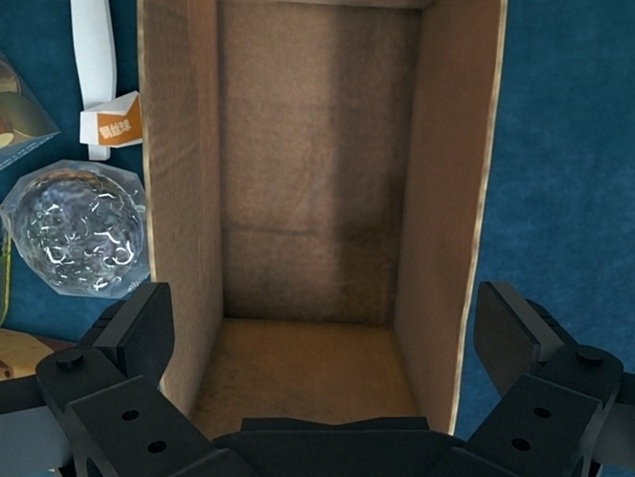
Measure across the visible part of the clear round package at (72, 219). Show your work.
Real span ≈ 8.8 cm
Edge pixels: (69, 160), (78, 295)
Apparent span = √((78 - 69)² + (295 - 160)²) = 135 px
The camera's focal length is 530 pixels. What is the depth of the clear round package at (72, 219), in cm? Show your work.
Depth = focal length · real span / apparent span = 530 · 8.8 / 135 = 34.5 cm
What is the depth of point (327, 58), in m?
0.338
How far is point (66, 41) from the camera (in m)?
0.337
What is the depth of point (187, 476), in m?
0.064
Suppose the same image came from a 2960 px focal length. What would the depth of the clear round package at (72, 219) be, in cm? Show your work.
Depth = focal length · real span / apparent span = 2960 · 8.8 / 135 = 192.9 cm
